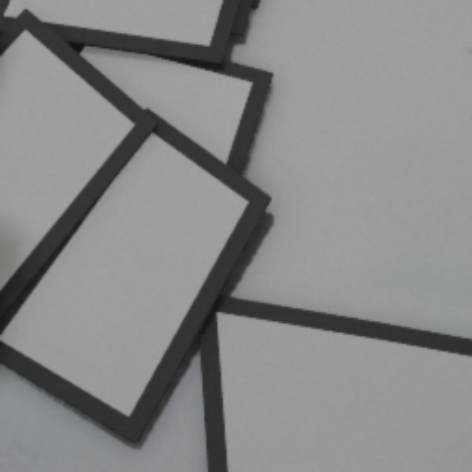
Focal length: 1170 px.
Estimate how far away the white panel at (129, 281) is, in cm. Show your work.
Physical span ≈ 11.7 cm
Endpoints: (54, 395), (213, 156)
Apparent span = √((213 − 54)² + (395 − 156)²) = 287 px
Depth = focal length × physical span ÷ apparent span = 1170 × 11.7 ÷ 287 = 47.7 cm
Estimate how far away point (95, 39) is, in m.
0.518
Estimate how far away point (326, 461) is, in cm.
44.6
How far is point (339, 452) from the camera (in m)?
0.448
